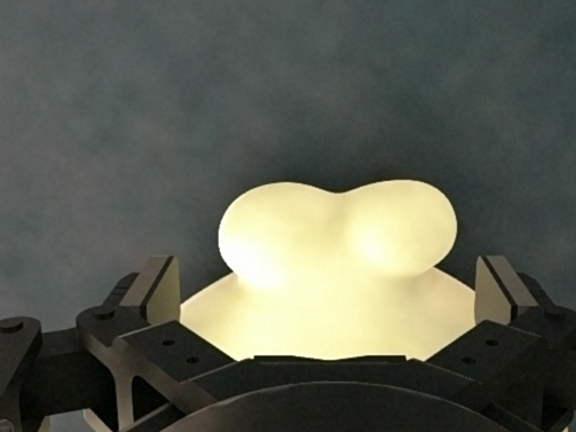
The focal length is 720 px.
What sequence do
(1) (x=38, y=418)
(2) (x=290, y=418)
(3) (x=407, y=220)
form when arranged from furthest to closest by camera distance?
(3) (x=407, y=220), (1) (x=38, y=418), (2) (x=290, y=418)

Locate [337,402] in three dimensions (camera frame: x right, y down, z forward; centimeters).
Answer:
(0.5, 2.1, 8.0)

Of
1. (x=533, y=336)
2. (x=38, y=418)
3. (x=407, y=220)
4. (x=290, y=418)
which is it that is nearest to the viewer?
(x=290, y=418)

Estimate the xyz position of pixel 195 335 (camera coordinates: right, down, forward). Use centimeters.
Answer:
(-1.8, 2.3, 14.3)

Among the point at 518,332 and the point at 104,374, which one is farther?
the point at 104,374

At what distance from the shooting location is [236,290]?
269 mm

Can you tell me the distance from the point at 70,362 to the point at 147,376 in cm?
3.1

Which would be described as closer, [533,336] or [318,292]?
[533,336]

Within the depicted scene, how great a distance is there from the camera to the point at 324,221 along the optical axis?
246 millimetres

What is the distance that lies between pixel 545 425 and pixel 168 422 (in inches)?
3.17

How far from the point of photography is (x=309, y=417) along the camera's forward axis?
0.256 ft

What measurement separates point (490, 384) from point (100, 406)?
0.087 m

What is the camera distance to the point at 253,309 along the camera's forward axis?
0.857 feet

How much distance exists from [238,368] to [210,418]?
4.2 cm

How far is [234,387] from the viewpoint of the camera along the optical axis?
119mm

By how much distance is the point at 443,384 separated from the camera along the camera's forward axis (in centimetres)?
11.8

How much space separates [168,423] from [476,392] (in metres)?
0.052

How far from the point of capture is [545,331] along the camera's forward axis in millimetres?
152

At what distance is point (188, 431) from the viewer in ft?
0.272

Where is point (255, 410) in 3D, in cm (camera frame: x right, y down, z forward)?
(-0.3, 2.2, 8.1)

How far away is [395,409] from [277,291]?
17.9cm

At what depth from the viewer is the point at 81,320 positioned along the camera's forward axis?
0.162m

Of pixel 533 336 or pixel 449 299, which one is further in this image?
pixel 449 299
